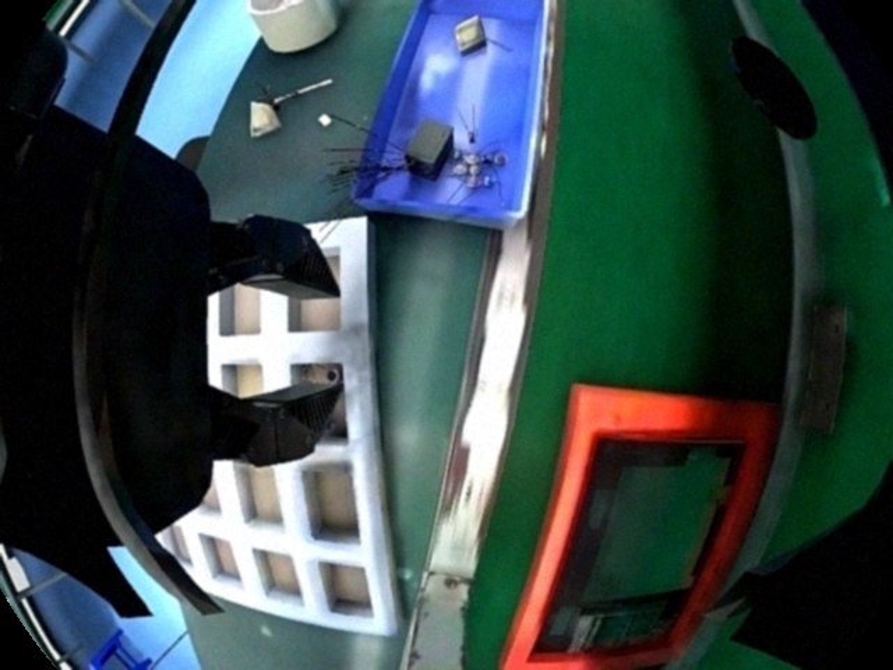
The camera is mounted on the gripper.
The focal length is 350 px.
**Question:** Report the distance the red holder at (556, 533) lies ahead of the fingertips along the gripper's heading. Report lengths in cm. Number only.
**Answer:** 3.6

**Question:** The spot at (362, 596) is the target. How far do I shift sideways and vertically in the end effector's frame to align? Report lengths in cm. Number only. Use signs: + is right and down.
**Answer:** (-0.5, +23.3)

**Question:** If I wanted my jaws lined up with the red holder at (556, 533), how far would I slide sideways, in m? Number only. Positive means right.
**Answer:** +0.155

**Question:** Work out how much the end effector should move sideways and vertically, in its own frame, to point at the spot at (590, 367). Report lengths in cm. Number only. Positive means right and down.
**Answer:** (+18.2, +2.1)

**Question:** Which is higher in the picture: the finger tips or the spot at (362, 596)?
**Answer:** The finger tips.

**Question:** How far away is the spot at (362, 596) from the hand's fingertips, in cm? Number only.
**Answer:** 23.9

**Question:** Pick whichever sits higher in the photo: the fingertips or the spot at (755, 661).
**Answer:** The fingertips.

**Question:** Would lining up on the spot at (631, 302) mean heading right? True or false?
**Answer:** True.

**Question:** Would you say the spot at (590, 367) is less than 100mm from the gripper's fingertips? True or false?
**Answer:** False.

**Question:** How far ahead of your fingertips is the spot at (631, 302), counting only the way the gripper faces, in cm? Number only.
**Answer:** 6.4

